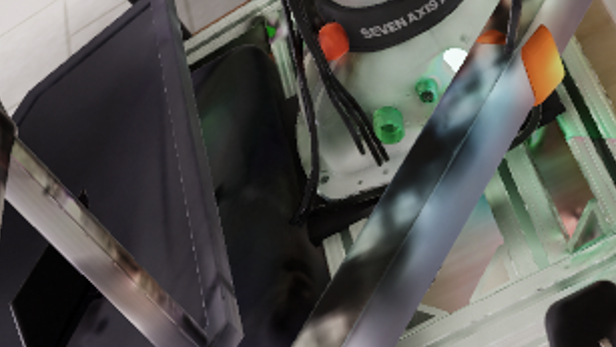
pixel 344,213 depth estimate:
1.05 m.
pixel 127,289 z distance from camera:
0.82 m.
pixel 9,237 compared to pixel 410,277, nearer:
Pixel 410,277.
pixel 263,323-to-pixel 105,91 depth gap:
0.17 m.
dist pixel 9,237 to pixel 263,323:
0.25 m.
